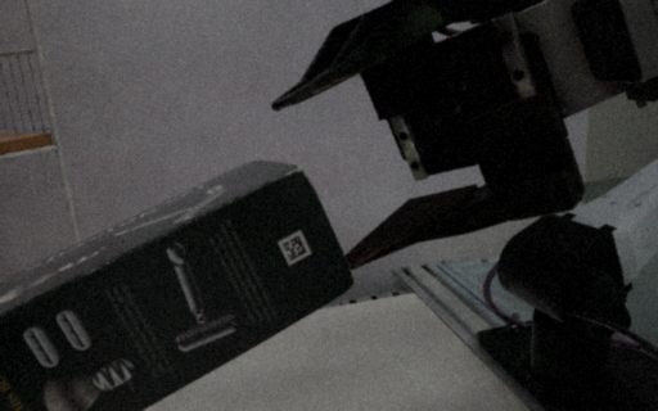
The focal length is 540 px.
Give the depth of the point at column 176, row 44 relative to the camera. (Unit: metres) Reply in plain English.
=> Measured from the camera, the point at column 176, row 44 is 0.623 m away.
whats closer to the camera the point at column 152, row 353 or the point at column 568, row 77
Reply in plain English.
=> In the depth comparison of the point at column 152, row 353 and the point at column 568, row 77, the closer one is the point at column 152, row 353.
Tell me: the point at column 89, row 358 or the white wire shelf seen at column 50, row 113, which is nearer the camera? Reply in plain English.
=> Between the point at column 89, row 358 and the white wire shelf seen at column 50, row 113, the one closer to the camera is the point at column 89, row 358.
The point at column 468, row 43 or the shelf board seen at column 37, row 139, farther from camera? Reply in plain English.
=> Comparing the shelf board seen at column 37, row 139 and the point at column 468, row 43, the more distant object is the shelf board seen at column 37, row 139.
Could you figure out which of the point at column 625, row 32 and the point at column 82, row 27 is farther away? Reply in plain English.
=> Of the point at column 625, row 32 and the point at column 82, row 27, the more remote from the camera is the point at column 82, row 27.
Between the shelf board seen at column 37, row 139 and the point at column 82, row 27, how far is it? (Unit: metres) Reply in plain English.
=> The shelf board seen at column 37, row 139 lies at a distance from the point at column 82, row 27 of about 0.212 m.
